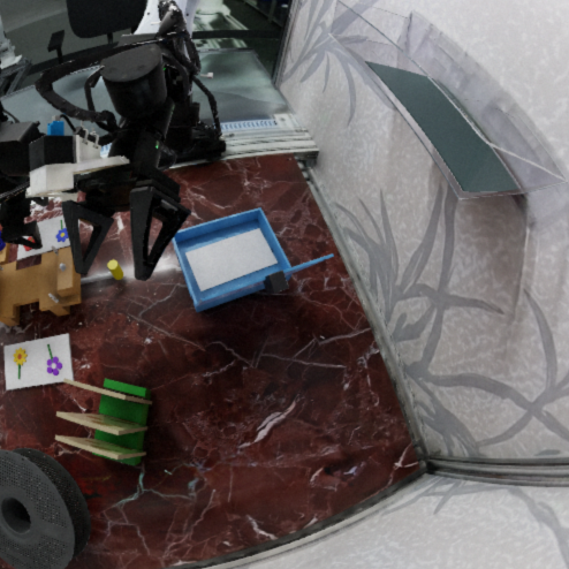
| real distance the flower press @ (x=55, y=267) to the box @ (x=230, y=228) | 315 millimetres |
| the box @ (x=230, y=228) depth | 544 millimetres |
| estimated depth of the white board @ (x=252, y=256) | 525 millimetres |
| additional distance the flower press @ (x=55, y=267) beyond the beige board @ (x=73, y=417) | 157 millimetres |
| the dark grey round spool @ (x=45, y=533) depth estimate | 227 millimetres |
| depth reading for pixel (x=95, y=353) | 412 millimetres |
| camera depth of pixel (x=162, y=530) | 326 millimetres |
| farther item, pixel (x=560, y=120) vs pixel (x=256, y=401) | Pixel (x=256, y=401) |
